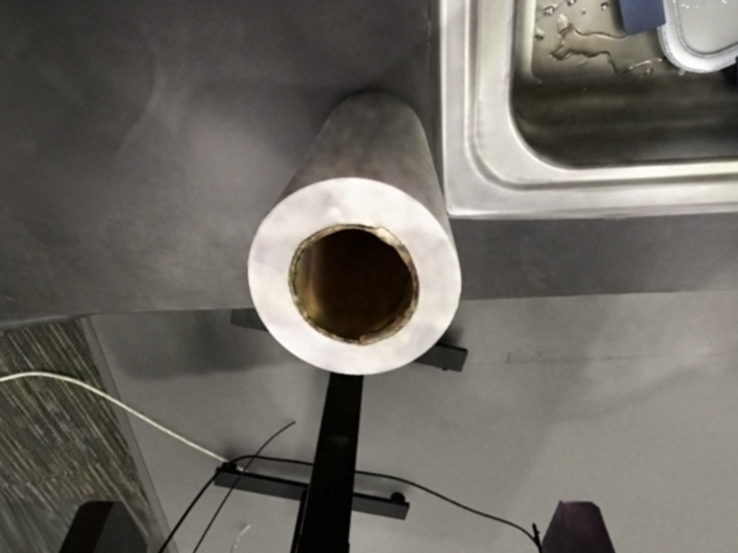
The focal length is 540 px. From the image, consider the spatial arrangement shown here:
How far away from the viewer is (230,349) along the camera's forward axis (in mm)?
1441

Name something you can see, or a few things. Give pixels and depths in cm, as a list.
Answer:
- white paper towel roll (330,290): 19.8 cm

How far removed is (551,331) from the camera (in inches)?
54.16

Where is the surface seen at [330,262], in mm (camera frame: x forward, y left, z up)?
(218, 15, 5)

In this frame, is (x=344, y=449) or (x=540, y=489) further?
(x=540, y=489)

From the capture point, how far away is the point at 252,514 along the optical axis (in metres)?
1.696

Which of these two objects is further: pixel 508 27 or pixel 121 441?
pixel 121 441

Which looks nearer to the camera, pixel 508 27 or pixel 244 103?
pixel 508 27

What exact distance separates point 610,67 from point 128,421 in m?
1.535

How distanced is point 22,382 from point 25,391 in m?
0.029

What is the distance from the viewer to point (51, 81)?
34.8 cm

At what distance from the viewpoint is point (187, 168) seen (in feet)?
1.200

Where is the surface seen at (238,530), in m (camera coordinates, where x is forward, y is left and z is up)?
(1.730, 0.432, -0.850)

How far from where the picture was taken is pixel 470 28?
32.3cm

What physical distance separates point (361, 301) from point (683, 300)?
4.491 feet

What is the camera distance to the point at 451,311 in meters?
0.169

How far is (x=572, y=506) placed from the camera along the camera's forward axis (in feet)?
0.317

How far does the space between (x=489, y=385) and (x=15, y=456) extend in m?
1.444
